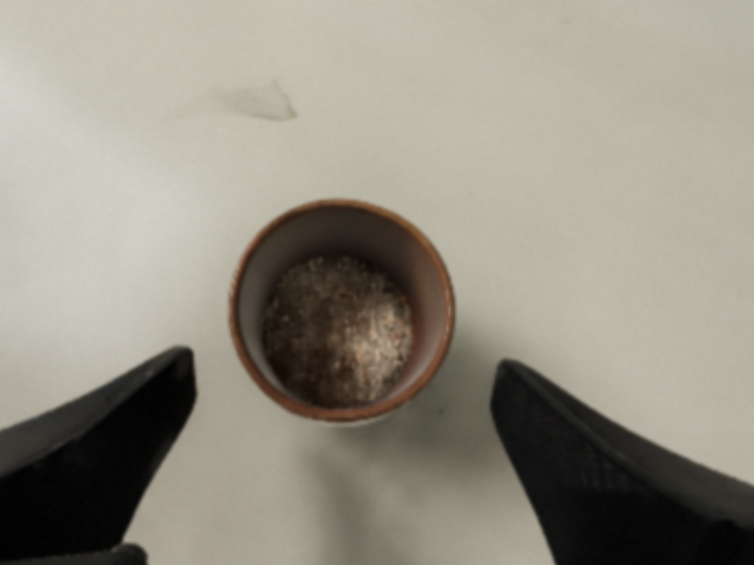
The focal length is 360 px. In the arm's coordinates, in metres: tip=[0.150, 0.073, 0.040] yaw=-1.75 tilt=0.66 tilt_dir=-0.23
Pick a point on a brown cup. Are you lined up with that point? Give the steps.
Brown cup: at (352, 344)
Where the gripper would land if it went straight down: (343, 378)
Gap right in the picture ≈ 0.003 m
Gap up in the picture ≈ 0.013 m
Picture right, in the arm's axes = (cos(yaw), sin(yaw)) = (cos(-1.75), sin(-1.75)) = (-0.178, -0.984)
Picture up, in the arm's axes = (-sin(yaw), cos(yaw)) = (0.984, -0.178)
Move = gap right × picture right + gap up × picture up = 0.003 × (-0.178, -0.984) + 0.013 × (0.984, -0.178) = (0.012, -0.005) m
New position = tip + move = (0.150, 0.073) + (0.012, -0.005) = (0.162, 0.068) m
Length of the move = √(0.012² + (-0.005)²) = 0.013 m
Lined up (within 0.02 m)? 0.013 < 0.02, so yes
